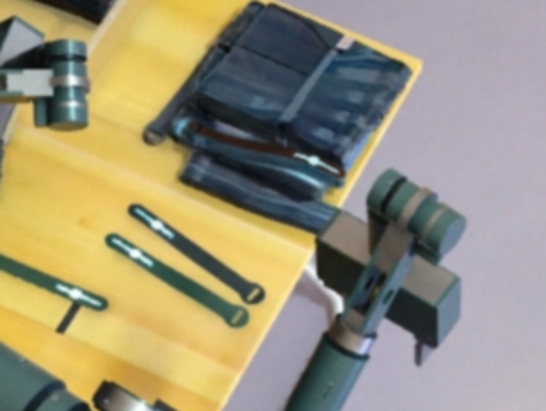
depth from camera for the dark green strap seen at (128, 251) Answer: Around 4.09 m.
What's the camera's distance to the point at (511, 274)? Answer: Looks like 4.65 m.
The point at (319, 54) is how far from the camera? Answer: About 4.15 m.
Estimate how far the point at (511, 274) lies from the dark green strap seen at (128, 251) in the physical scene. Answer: 0.74 m
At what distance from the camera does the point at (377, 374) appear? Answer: About 4.58 m.
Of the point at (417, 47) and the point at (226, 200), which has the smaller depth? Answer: That would be the point at (226, 200).
